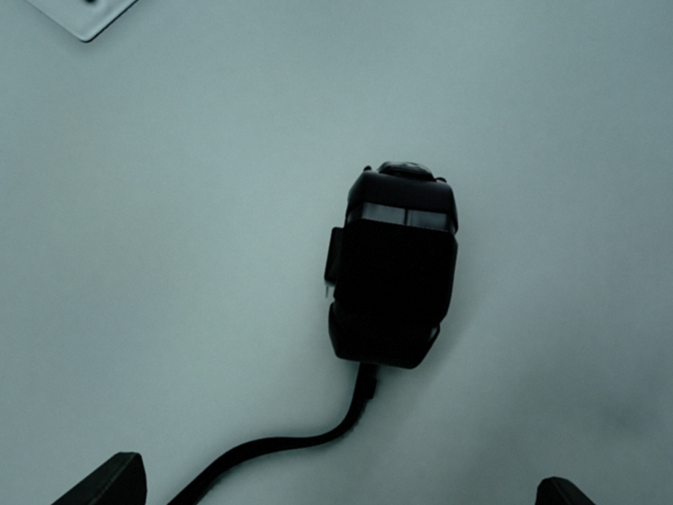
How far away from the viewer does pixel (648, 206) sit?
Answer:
approximately 26.3 cm
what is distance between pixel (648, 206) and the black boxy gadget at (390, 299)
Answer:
approximately 19.2 cm
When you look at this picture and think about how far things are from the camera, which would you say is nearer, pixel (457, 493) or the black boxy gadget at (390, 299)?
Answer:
the black boxy gadget at (390, 299)
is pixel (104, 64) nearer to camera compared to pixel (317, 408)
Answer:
no
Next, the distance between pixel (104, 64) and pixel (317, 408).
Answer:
approximately 24.3 cm
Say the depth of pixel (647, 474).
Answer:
approximately 22.0 cm
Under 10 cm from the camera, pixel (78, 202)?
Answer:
no
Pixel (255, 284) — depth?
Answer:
approximately 24.1 cm
